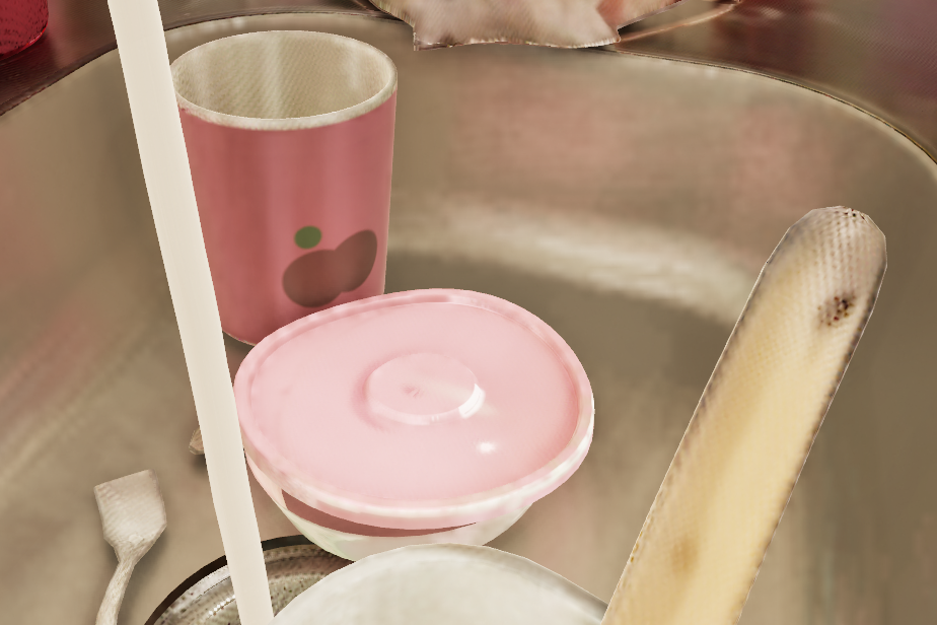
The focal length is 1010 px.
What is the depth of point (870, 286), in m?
0.159
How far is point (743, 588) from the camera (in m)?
0.155
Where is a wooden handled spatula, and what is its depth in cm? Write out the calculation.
Position in the image: (698, 611)
Endpoints: (688, 423), (800, 472)
Size in the image = √((800 - 688)² + (472 - 423)²) = 122 px
Real size ≈ 1.9 cm
Distance = focal length × real size / size in the image = 1010 × 1.9 / 122 = 15.7 cm
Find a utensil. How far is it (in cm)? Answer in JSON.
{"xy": [117, 501], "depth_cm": 31.5}
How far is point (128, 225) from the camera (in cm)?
40.4
